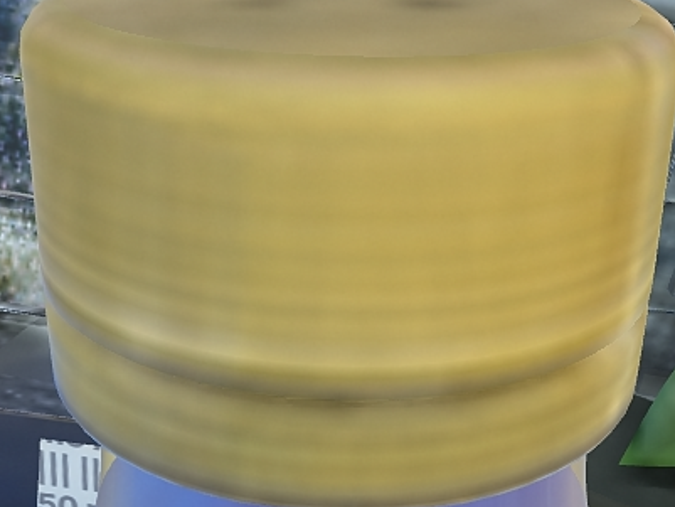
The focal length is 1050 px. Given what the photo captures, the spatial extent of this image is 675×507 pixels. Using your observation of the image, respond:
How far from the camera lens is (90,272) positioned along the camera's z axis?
0.043m

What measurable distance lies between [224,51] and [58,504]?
1.222 feet

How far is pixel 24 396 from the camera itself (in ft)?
1.239

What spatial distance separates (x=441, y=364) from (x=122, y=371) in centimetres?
1.3

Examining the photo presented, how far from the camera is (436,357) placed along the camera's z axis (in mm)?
40

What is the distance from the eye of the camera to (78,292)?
0.044m

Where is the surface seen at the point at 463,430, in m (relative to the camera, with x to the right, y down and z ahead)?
(0.005, 0.007, 0.041)

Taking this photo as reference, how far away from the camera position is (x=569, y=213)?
0.040 metres

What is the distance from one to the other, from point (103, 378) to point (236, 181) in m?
0.012

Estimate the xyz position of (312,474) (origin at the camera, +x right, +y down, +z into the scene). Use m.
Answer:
(-0.001, 0.009, 0.041)

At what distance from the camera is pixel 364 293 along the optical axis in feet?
0.125

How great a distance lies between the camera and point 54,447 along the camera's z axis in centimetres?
37.3

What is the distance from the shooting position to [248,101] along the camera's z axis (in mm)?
36

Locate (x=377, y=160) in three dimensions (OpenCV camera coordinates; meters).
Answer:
(0.001, -0.003, 0.036)

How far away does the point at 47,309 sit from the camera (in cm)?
4.9

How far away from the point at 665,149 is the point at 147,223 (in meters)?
0.022

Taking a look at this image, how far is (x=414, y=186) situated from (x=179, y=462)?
0.61 inches
